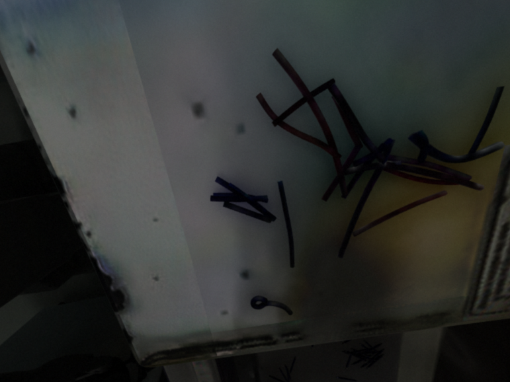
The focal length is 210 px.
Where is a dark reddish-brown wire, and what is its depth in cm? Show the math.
Position in the image: (299, 82)
Opposite edges: (276, 49), (336, 146)
Apparent size = √((336 − 276)² + (146 − 49)²) = 114 px
Real size ≈ 3.7 cm
Distance = focal length × real size / apparent size = 210 × 3.7 / 114 = 6.8 cm
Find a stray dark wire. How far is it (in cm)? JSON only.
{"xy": [288, 217], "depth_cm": 8.4}
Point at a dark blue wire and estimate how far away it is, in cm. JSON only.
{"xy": [435, 152], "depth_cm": 7.5}
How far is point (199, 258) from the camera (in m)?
0.094
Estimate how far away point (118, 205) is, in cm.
8.5
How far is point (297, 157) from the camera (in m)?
0.079
